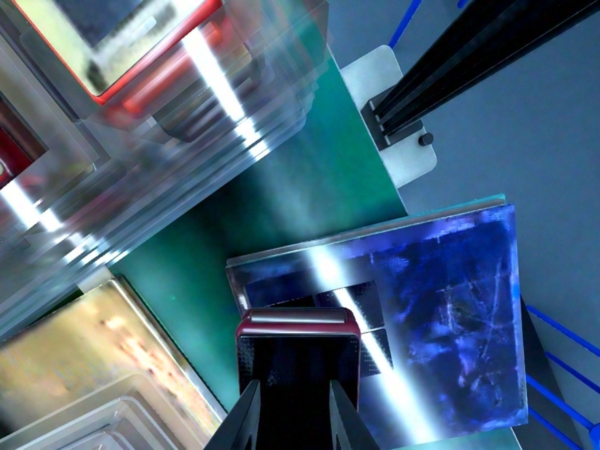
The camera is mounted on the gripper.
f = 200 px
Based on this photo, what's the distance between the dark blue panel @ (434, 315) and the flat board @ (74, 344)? Roughly 14.1 in in a straight line.
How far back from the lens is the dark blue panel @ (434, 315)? Maybe 7.6 in.
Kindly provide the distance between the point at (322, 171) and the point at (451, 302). roughly 6.9 in
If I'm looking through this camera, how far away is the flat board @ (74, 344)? Somewhere near 7.8 in.
